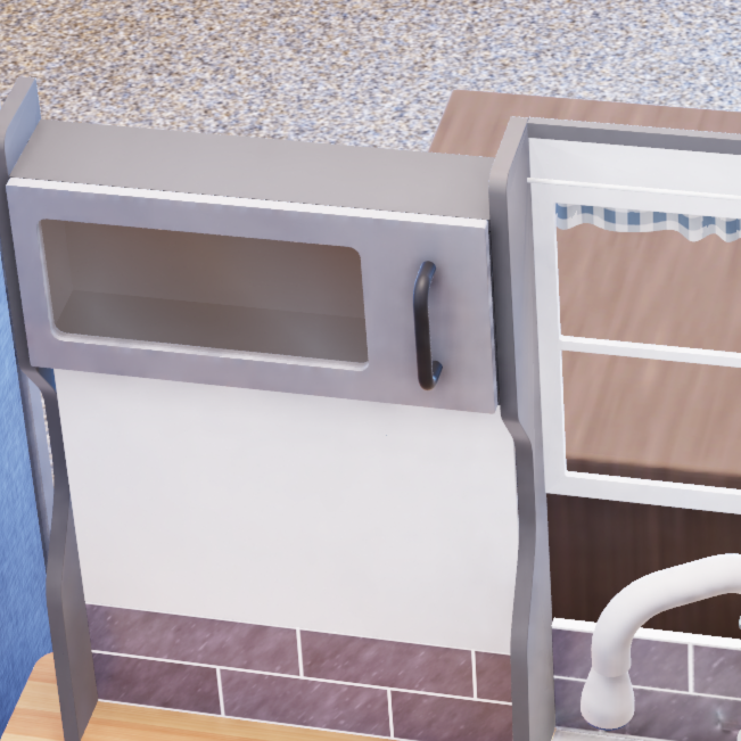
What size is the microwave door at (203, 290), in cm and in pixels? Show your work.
True span: about 32.1 cm
Edges: (18, 274), (492, 317)
Apparent span = sqrt((492 - 18)^2 + (317 - 274)^2) = 476 px
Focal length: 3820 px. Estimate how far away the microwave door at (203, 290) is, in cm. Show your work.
Distance from the camera = focal length * true span / apparent span = 3820 * 32.1 / 476 = 257.6 cm
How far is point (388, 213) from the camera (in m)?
2.437
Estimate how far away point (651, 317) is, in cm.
289.3
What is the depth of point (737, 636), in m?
2.836
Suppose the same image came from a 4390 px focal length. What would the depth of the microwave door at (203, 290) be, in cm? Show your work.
Distance from the camera = focal length * true span / apparent span = 4390 * 32.1 / 476 = 296.0 cm
